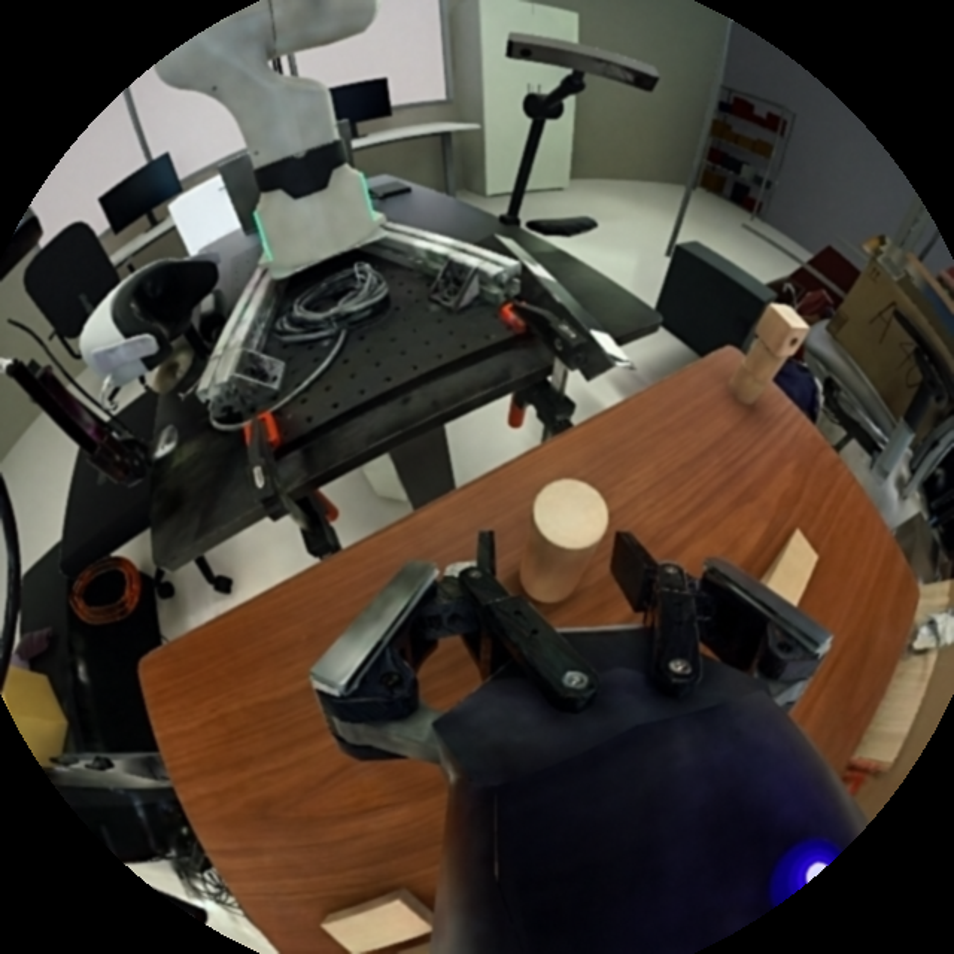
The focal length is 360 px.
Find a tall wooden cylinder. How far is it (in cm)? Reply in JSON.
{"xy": [583, 522], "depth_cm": 13.8}
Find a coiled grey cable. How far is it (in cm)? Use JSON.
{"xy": [297, 313], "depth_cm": 32.7}
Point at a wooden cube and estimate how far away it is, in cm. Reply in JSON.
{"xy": [787, 325], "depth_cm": 17.1}
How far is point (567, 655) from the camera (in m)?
0.07
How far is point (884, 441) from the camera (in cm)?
50.3
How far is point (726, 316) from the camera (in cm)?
112.1
